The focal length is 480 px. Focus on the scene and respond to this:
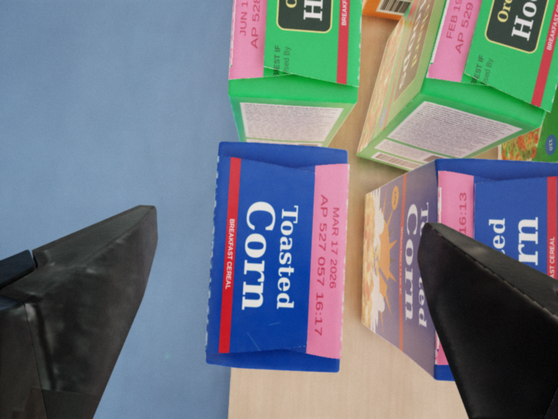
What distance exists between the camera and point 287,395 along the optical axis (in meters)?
0.268

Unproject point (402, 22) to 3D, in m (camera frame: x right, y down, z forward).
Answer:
(0.064, -0.097, 0.250)

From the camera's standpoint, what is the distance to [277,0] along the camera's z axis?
0.161 m

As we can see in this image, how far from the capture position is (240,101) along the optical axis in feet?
0.545

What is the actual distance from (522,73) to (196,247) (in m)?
0.219

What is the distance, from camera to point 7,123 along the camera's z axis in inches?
12.58

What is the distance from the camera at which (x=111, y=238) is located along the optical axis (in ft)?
0.277

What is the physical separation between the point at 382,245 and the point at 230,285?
0.325 ft

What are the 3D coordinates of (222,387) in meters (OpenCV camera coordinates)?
(-0.037, 0.115, 0.311)

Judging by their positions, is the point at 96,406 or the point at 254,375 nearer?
the point at 96,406

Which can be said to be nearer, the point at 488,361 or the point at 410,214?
the point at 488,361

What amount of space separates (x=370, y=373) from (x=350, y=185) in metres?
0.107

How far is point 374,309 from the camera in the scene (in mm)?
242

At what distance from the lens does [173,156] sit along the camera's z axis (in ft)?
1.054

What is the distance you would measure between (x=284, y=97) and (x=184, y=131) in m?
0.176

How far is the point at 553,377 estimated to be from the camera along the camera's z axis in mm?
67

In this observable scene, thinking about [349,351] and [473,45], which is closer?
[473,45]
